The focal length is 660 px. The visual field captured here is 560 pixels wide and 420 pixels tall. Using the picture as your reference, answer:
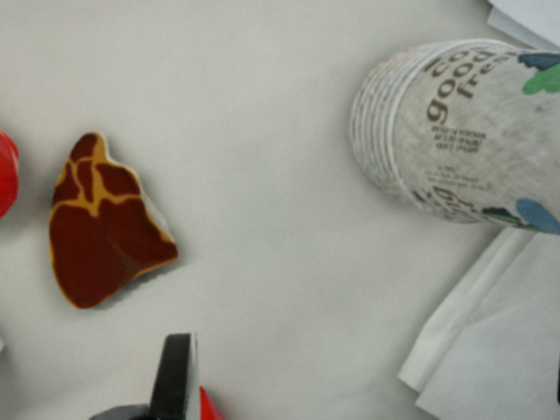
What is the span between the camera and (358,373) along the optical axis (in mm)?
405

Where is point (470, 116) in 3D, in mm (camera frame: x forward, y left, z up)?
(259, -74, 37)

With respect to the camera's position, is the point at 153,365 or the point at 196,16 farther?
the point at 153,365

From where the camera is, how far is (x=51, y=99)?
0.338 metres

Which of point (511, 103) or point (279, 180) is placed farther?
point (279, 180)

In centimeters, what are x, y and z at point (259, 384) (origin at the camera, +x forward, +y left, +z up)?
(39.3, 1.2, -10.4)

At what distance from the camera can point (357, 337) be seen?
400mm

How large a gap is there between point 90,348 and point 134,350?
0.081 feet

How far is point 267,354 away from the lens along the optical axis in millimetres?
390

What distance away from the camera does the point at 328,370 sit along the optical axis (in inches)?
15.76

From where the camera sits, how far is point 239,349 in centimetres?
38.6

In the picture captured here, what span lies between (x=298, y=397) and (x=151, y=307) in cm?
10.6

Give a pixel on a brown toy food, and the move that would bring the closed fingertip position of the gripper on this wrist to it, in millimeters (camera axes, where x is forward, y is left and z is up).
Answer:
(107, 200), offset (173, 113, 39)

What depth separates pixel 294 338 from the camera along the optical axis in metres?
0.392

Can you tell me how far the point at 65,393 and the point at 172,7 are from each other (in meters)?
0.222

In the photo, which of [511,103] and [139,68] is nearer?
[511,103]

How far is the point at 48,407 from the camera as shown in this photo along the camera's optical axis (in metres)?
0.368
